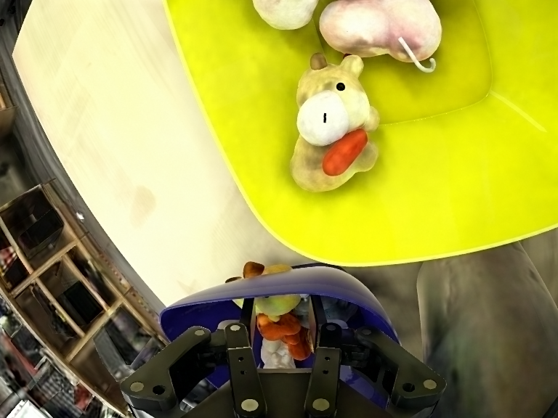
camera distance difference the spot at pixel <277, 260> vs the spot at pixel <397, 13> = 14.8 cm
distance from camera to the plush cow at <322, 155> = 11.9 cm
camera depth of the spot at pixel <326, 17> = 11.0 cm
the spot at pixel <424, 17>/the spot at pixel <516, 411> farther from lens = the spot at pixel <424, 17>
